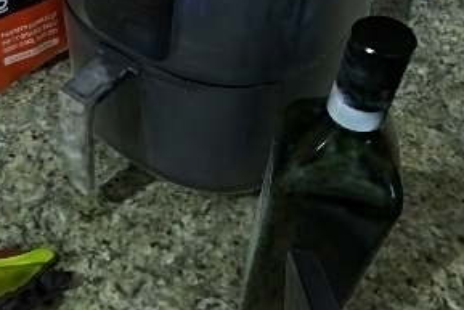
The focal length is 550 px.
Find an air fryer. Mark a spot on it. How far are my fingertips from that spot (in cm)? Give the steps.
Where the fingertips would meet: at (124, 256), depth ≈ 15.8 cm
Air fryer: at (220, 134), depth ≈ 46.6 cm
Ahead = object depth − fingertip depth = 46.6 − 15.8 = 30.8 cm
Right of the fingertips ≈ 6.2 cm
Down from the fingertips ≈ -0.5 cm
Distance = √(ahead² + right² + down²) = √(30.8² + 6.2² + (-0.5)²) = 31.4 cm
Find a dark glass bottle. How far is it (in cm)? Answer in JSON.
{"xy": [357, 198], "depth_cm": 30.0}
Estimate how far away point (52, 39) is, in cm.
65.8
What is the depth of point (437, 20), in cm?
55.0
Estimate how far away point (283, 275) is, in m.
0.37
